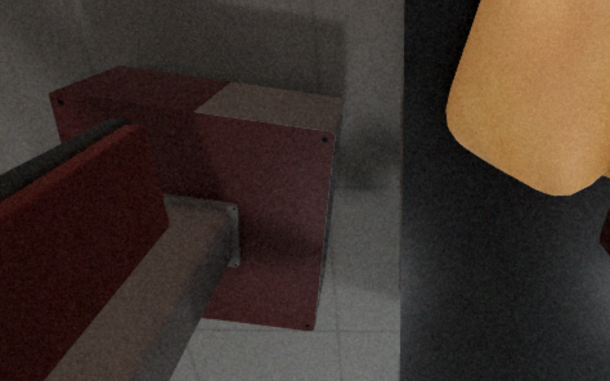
Question: From the camera's point of view, is the point at column 287, row 94 more than 50 centimeters away? (yes/no)
Answer: Yes.

Question: Estimate the distance between the camera and the pastry at column 556, row 89. [centimetres]
Answer: 13.0

Question: If you measured straight from the point at column 89, row 187 to the pastry at column 556, row 89 with a ruler, what would you get in centimetres?
Answer: 13.3

Question: Report the point-to-point distance between the point at column 263, row 110 and the point at column 93, row 317. [centimetres]
Answer: 90.5

Question: What's the straight distance from the point at column 588, row 104 over to the point at column 431, row 358 in centimetres?
Answer: 18.7

Question: Find how much deeper the point at column 431, row 358 is than the point at column 89, row 187 in this image. [centimetres]
Answer: 19.0

